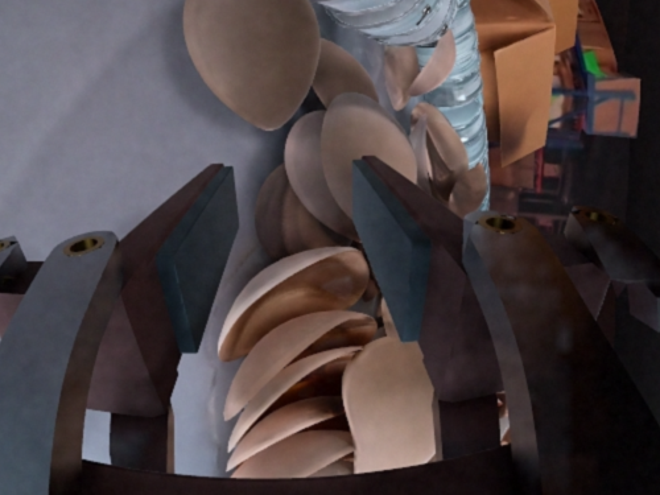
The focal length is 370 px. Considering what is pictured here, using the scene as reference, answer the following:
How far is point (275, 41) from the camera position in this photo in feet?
0.519

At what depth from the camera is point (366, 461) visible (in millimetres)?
224

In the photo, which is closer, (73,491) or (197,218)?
(73,491)

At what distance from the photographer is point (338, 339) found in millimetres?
279

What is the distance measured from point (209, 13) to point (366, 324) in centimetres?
22.1

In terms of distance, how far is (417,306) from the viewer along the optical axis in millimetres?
58

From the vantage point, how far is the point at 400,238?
0.059m

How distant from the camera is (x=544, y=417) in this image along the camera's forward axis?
1.7cm

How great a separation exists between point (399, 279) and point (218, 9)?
5.81 inches

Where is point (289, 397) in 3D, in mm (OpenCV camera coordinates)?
(-31, 120, 274)

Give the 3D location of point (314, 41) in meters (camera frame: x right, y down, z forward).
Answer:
(-0.008, -0.117, 0.186)

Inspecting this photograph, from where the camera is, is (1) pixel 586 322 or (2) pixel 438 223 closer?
(1) pixel 586 322

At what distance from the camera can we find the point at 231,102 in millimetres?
170

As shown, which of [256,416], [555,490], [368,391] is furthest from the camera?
[368,391]

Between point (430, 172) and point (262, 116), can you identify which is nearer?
point (262, 116)

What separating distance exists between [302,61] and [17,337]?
19.2cm

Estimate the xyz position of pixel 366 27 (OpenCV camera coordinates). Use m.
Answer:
(0.032, -0.183, 0.267)

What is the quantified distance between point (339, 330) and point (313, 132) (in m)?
0.144

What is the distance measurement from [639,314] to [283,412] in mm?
236

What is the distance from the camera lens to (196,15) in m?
0.133

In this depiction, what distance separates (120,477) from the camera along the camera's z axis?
1.8cm

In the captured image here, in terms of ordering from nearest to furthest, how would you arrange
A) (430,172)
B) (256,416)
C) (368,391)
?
(256,416) → (368,391) → (430,172)

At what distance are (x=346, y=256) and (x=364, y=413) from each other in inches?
4.20
